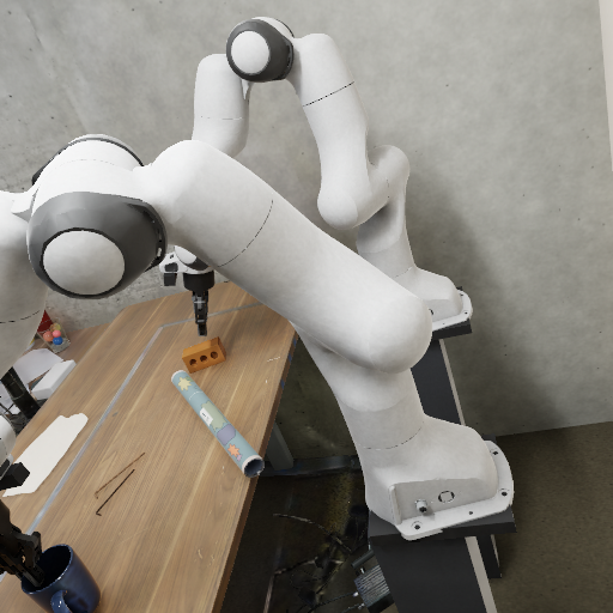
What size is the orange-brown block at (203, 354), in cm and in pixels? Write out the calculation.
Actual size ≈ 10.6 cm
Edge pixels: (184, 362), (223, 348)
Size in the image = √((223 - 184)² + (362 - 348)²) = 41 px
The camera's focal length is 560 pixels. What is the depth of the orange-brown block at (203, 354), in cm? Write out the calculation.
Depth = focal length × actual size / size in the image = 560 × 10.6 / 41 = 144.8 cm
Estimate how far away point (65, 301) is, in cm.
205.7
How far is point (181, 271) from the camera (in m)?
1.292
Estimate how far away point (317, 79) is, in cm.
101.6
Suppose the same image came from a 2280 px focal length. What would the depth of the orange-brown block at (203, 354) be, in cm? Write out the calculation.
Depth = focal length × actual size / size in the image = 2280 × 10.6 / 41 = 589.5 cm
